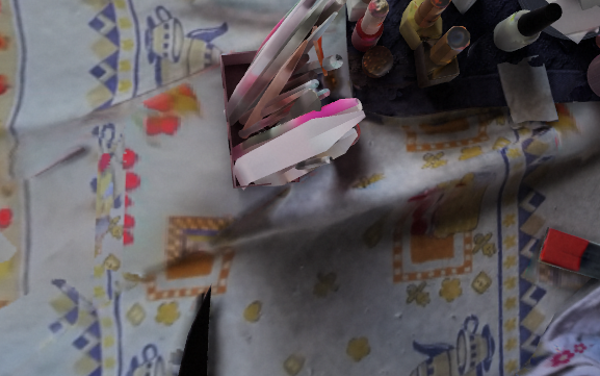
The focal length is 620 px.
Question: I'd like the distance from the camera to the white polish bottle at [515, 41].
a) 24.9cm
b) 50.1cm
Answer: b) 50.1cm

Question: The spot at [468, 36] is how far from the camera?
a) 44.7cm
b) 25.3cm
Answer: a) 44.7cm

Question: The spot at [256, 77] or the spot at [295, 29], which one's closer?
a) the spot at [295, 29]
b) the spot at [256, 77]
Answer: a) the spot at [295, 29]

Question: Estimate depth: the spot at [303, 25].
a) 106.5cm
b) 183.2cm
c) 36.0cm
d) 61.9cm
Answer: c) 36.0cm

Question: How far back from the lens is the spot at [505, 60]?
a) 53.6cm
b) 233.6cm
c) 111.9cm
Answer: a) 53.6cm

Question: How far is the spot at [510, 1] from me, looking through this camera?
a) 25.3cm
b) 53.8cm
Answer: b) 53.8cm

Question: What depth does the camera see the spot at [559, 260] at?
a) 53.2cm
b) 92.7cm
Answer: a) 53.2cm

